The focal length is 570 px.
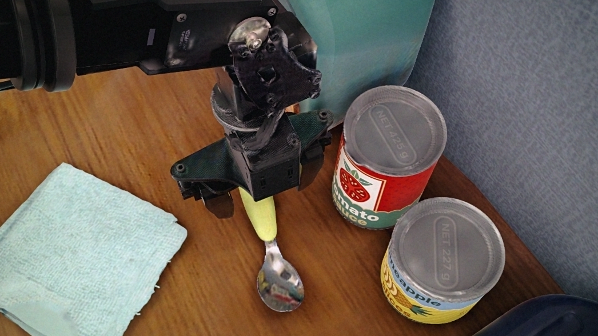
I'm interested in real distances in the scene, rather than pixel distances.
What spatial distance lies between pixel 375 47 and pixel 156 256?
203mm

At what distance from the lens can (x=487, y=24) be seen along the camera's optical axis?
0.346 m

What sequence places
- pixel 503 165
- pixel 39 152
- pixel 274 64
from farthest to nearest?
pixel 39 152
pixel 503 165
pixel 274 64

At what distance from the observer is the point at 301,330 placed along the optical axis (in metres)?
0.374

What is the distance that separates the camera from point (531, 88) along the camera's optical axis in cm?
33.7

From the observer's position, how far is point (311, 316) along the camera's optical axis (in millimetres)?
379

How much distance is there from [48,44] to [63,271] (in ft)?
0.777

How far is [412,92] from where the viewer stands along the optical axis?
368 millimetres

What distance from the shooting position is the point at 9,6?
18.6 centimetres

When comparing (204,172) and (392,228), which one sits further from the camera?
(392,228)

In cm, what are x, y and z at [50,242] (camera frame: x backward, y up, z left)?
(-39.8, -5.1, 17.2)

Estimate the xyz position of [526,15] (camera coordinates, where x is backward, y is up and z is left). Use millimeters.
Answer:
(-314, 84, -126)

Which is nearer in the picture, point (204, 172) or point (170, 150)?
point (204, 172)

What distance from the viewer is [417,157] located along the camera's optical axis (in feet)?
1.150

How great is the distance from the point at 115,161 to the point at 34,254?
88 millimetres

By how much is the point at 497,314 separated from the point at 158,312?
0.227 m

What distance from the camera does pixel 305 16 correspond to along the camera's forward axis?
1.064 feet
